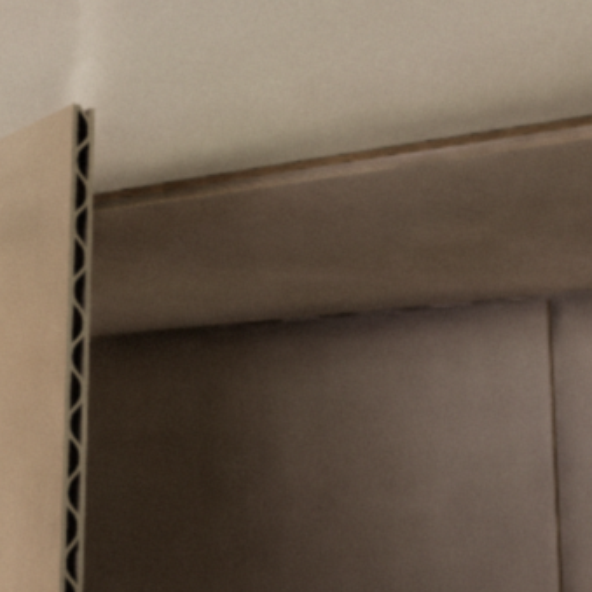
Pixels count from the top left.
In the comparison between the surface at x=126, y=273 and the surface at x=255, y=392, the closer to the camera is the surface at x=126, y=273.
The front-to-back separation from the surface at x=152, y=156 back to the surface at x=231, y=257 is 38mm.
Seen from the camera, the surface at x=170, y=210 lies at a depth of 176mm.
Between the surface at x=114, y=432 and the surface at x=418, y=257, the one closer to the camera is the surface at x=418, y=257.
